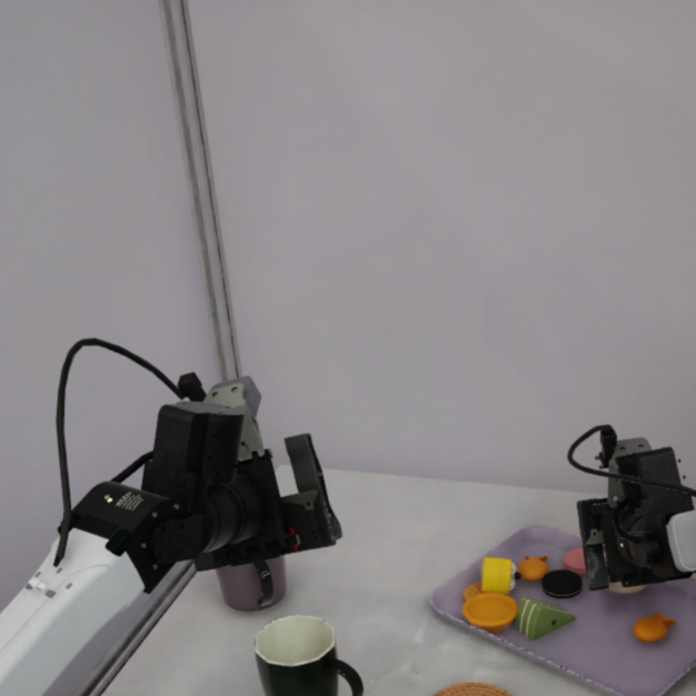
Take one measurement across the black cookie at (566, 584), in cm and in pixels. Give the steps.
Actual size ≈ 4.7 cm
Edge pixels: (541, 584), (582, 584)
Apparent size = 582 − 541 = 41 px
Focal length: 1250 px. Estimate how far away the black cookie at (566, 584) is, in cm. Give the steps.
Distance from the camera = focal length × actual size / apparent size = 1250 × 4.7 / 41 = 143.3 cm
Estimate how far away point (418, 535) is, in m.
1.642
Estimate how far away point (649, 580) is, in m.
1.375
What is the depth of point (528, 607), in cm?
141.2
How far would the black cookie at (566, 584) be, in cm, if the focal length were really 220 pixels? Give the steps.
Distance from the camera = focal length × actual size / apparent size = 220 × 4.7 / 41 = 25.2 cm
